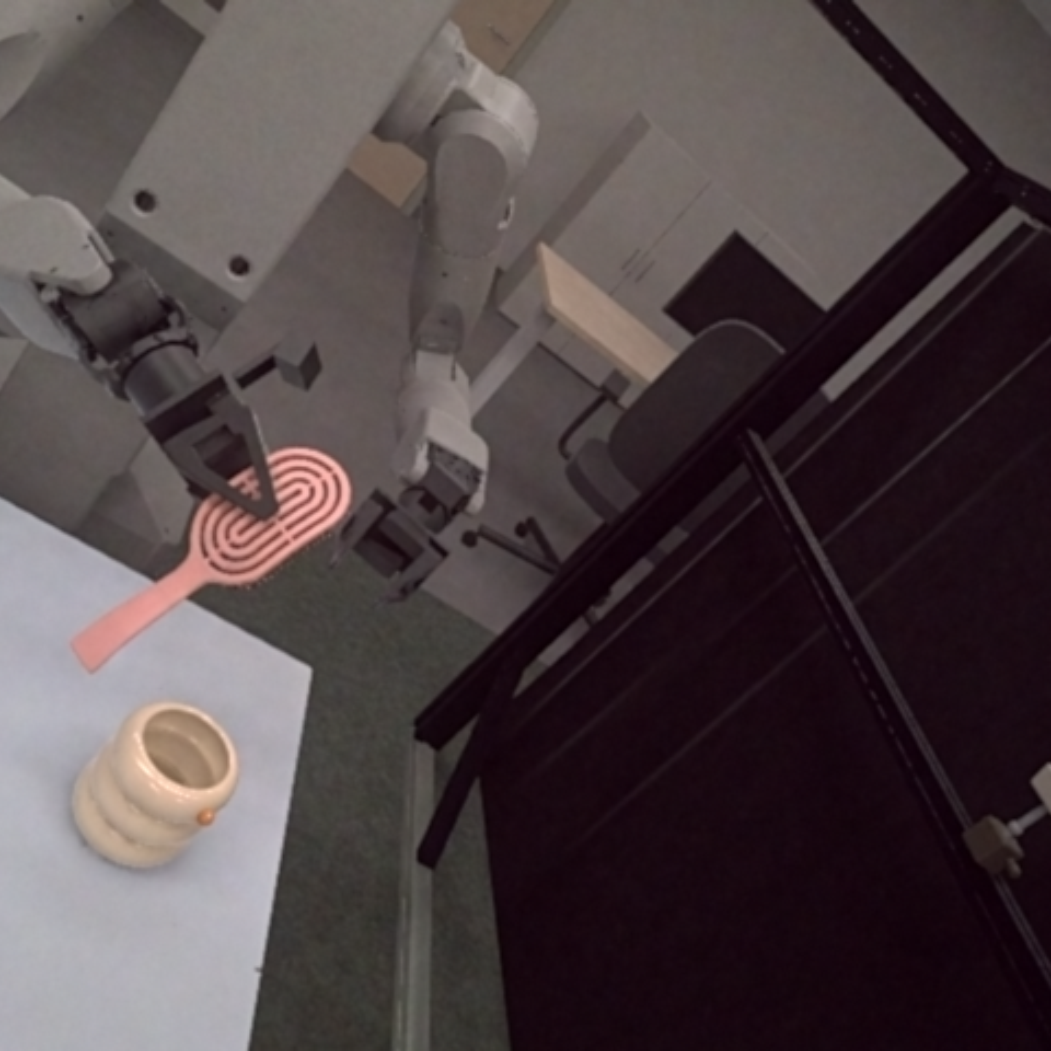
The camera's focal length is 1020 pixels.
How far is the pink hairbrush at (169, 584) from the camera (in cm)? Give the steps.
Actual size ~ 22.4 cm
Endpoints: (73, 650), (340, 468)
Size in the image = sqrt((340 - 73)**2 + (650 - 468)**2) = 323 px
Depth = focal length * actual size / size in the image = 1020 * 22.4 / 323 = 70.7 cm
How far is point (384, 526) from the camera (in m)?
1.030
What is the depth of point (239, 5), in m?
1.021
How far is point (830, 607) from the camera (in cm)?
141.9
